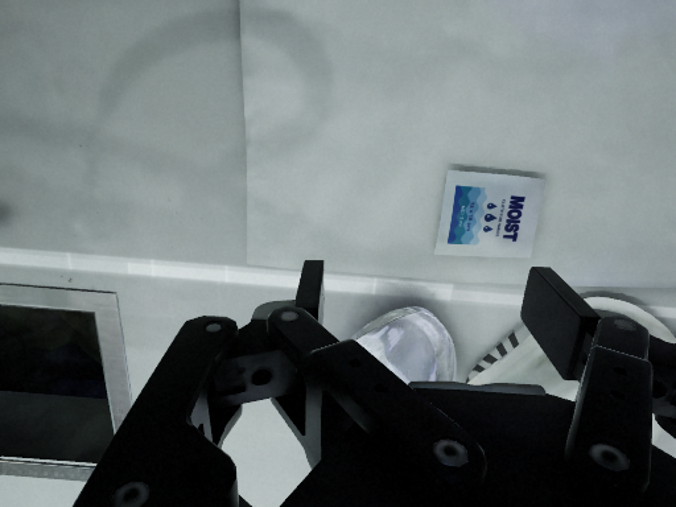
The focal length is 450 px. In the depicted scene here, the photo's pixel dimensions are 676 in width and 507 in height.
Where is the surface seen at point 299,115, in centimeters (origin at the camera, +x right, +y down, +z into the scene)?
(-2.2, -7.7, 24.9)

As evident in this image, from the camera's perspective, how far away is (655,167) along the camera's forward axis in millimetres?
256

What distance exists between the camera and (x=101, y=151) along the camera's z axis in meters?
0.26

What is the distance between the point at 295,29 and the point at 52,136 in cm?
15.5

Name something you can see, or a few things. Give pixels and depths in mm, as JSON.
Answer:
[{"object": "moist wipe packet", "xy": [486, 202], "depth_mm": 262}]

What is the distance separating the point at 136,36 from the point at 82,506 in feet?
0.79

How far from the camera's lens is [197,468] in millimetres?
75

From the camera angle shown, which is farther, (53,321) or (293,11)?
(53,321)

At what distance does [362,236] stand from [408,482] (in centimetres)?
21.2

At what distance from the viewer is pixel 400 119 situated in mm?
249

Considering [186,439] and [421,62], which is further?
[421,62]

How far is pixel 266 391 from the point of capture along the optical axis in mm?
117

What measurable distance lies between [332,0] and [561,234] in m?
0.19

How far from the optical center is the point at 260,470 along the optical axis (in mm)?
370

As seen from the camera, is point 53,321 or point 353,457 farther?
point 53,321

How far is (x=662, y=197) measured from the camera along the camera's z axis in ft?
0.86

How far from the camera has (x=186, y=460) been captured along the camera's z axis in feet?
0.24

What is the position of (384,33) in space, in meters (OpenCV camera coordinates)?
(0.024, -0.112, 0.229)
